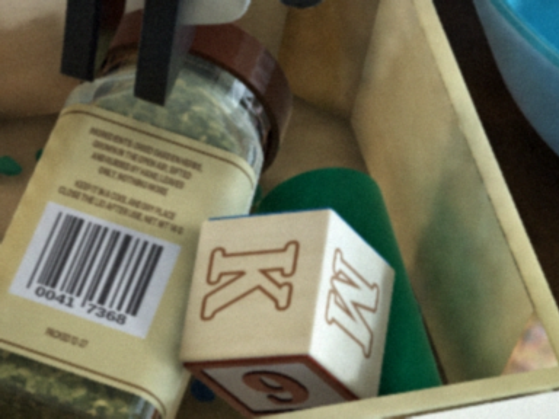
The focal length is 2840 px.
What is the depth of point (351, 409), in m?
0.53
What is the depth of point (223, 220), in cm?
56.0
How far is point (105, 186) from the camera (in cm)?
56.9
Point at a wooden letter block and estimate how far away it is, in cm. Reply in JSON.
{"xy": [304, 269], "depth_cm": 54.5}
